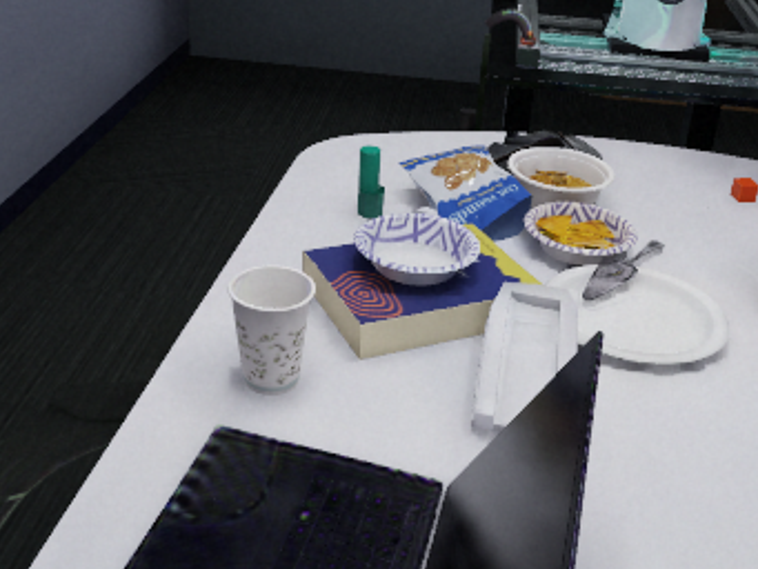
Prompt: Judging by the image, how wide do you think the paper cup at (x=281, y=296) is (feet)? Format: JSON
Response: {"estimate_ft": 0.2}

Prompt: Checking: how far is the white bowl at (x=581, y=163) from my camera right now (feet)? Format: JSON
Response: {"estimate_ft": 5.0}

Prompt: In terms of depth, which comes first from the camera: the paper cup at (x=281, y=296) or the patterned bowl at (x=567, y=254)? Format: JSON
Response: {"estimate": "paper cup"}

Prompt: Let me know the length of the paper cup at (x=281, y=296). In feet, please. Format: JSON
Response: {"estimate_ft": 0.4}

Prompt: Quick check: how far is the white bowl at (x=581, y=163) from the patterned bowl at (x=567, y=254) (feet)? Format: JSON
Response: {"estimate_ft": 0.8}

